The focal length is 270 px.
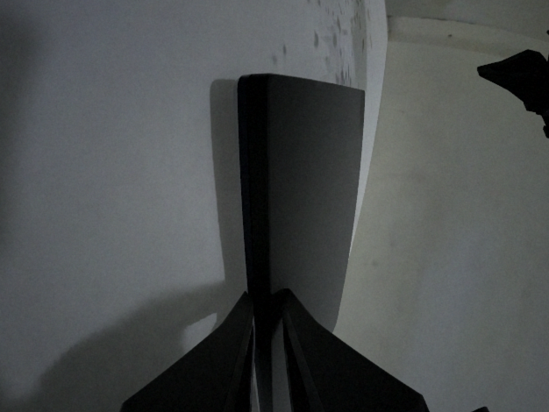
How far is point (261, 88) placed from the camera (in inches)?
2.65

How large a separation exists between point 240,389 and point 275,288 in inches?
1.58

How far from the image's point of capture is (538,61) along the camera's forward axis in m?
0.15

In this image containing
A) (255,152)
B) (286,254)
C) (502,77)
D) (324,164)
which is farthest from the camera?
(502,77)

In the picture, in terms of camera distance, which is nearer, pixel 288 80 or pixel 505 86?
pixel 288 80

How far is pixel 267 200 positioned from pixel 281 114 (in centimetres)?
2.6

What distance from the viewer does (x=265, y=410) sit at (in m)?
0.14

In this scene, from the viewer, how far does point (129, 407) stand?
3.4cm

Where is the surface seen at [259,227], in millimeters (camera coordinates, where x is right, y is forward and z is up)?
(-5, 85, -7)

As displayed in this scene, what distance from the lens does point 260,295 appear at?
9.7 cm

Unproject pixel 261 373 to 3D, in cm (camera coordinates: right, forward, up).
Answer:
(-0.6, 12.1, -8.6)

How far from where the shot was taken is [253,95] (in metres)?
0.07

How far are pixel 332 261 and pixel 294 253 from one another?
0.351ft

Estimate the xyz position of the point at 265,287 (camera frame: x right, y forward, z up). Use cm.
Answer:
(-0.3, 9.4, -2.9)

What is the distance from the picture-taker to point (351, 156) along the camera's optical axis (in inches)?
8.07

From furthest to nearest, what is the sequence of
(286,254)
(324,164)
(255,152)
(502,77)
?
(502,77) > (324,164) > (286,254) > (255,152)

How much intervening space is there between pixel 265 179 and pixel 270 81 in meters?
0.03

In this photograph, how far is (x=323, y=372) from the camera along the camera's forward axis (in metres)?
0.05

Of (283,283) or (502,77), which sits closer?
(283,283)

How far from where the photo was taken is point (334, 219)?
0.18 m

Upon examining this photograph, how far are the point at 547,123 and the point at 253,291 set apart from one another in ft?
1.12

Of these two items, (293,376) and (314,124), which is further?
(314,124)
